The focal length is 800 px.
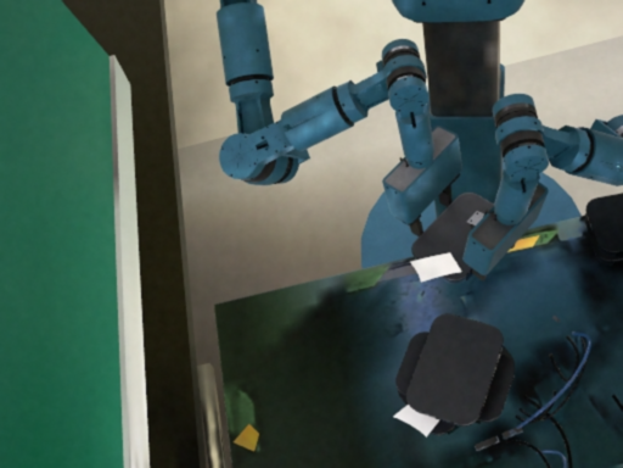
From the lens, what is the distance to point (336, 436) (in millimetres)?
1290

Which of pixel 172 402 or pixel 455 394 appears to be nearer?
pixel 455 394

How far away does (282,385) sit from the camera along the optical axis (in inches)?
53.34

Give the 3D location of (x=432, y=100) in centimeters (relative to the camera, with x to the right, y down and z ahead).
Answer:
(22.5, -24.7, 149.0)

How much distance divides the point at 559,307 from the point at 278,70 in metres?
1.74

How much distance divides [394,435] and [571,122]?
1.53 metres

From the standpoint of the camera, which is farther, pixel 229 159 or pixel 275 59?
pixel 275 59

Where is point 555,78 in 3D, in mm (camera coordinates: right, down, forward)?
(786, -500, 2587)

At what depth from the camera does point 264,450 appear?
1.30m

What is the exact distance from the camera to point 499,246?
45.84 inches

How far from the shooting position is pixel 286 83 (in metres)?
2.80

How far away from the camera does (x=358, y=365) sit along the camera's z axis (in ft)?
4.43

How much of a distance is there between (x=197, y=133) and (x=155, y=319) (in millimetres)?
1345

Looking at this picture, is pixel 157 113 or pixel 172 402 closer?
pixel 172 402

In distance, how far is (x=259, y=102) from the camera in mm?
1332

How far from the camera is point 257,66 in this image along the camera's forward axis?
52.12 inches

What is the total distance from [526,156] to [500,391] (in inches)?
14.50
